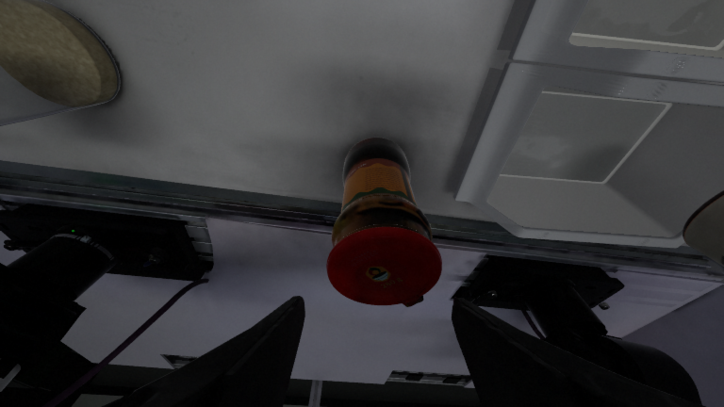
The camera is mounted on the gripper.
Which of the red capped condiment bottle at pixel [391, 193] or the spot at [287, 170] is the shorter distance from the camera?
Should be the red capped condiment bottle at pixel [391, 193].
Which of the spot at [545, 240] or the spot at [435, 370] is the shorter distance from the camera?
Should be the spot at [545, 240].
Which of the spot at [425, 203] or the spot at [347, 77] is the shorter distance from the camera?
Should be the spot at [347, 77].
